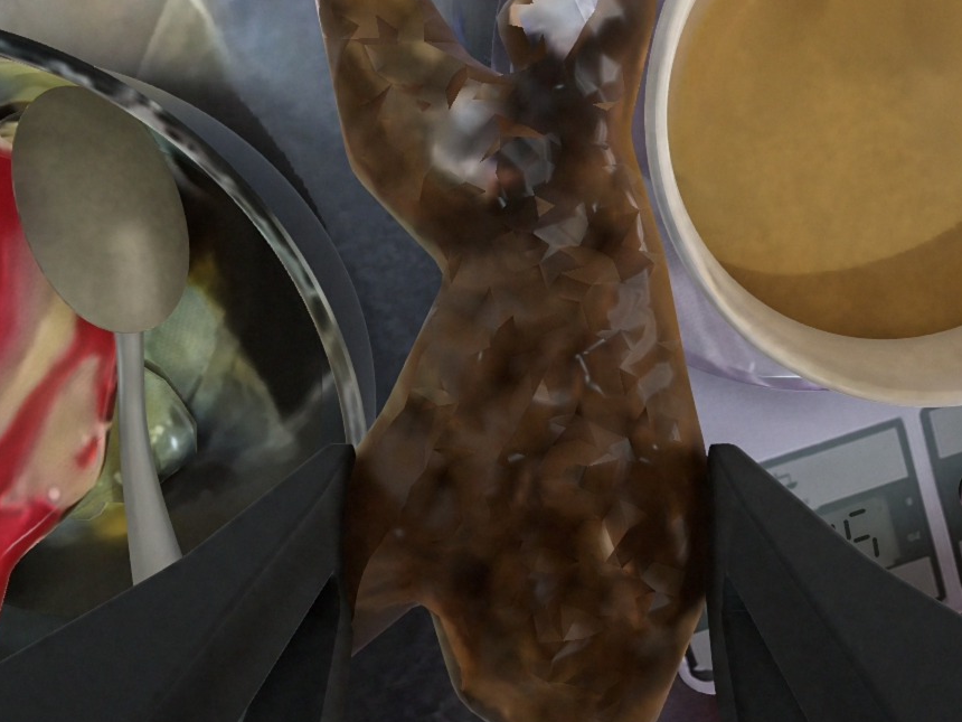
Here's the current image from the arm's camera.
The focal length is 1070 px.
| remaining stroke from fingertips to the metal spoon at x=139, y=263 | 122 millimetres |
| end effector lateral offset to the metal spoon | left: 92 millimetres |
